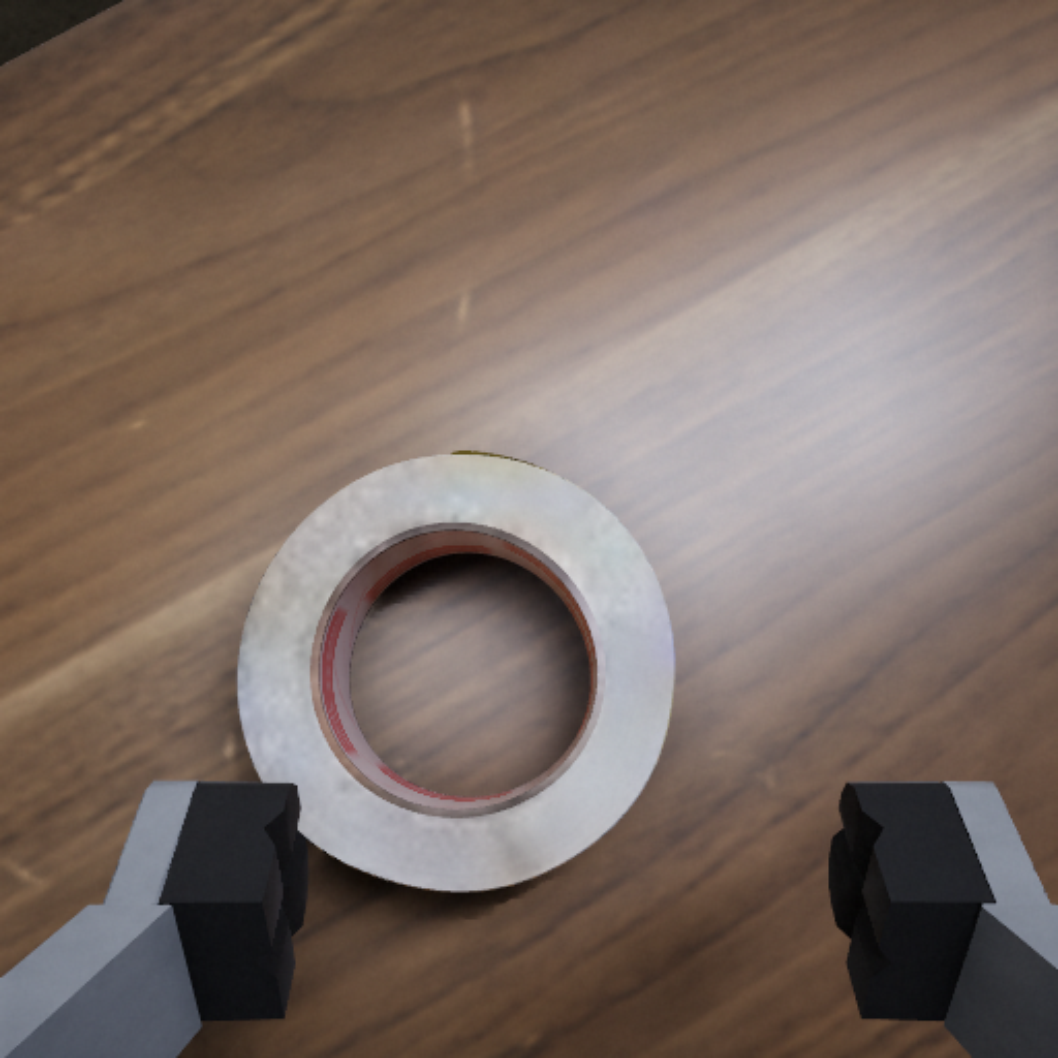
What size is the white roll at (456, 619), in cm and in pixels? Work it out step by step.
Physical size ≈ 6.6 cm
Endpoints: (456, 454), (456, 892)
Size in pixels = 892 − 454 = 438 px
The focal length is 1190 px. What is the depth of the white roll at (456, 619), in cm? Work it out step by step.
Distance from the camera = focal length × physical size / size in pixels = 1190 × 6.6 / 438 = 17.9 cm
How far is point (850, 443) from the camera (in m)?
0.213
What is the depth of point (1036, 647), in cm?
20.7
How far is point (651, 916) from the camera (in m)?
0.201
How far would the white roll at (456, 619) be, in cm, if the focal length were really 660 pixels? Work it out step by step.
Distance from the camera = focal length × physical size / size in pixels = 660 × 6.6 / 438 = 9.9 cm
